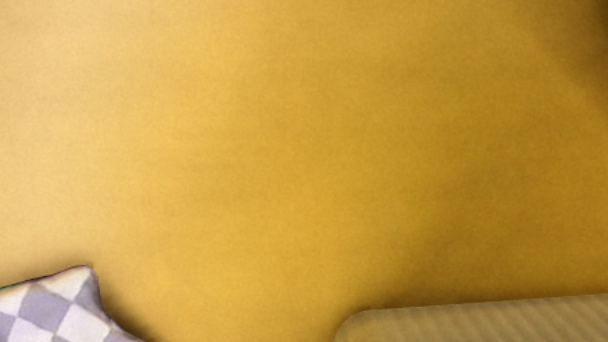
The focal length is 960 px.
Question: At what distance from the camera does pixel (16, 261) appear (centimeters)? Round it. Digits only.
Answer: 34

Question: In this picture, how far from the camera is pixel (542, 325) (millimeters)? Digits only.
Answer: 334

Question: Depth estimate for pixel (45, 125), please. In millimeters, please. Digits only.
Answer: 331

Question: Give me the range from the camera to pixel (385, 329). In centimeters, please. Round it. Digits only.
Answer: 34

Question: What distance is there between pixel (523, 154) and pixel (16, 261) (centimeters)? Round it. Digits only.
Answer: 19

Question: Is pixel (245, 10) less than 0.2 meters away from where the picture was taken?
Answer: No.

